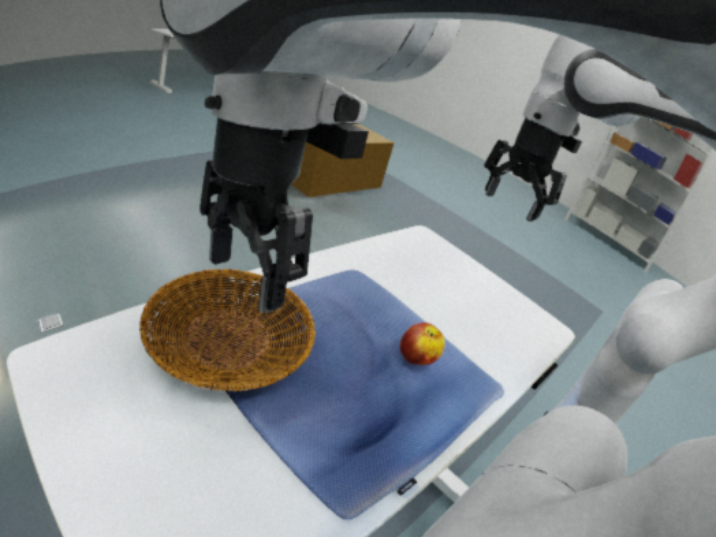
What's the distance from my viewpoint to the basket at (209, 332) (m)?
It's 0.717 metres away.
Depth-wise, the apple at (421, 351) or the spot at (402, 234): which comes first?
The closer one is the apple at (421, 351).
Is the gap between the camera and the spot at (103, 439) smaller than 0.3 metres?
No
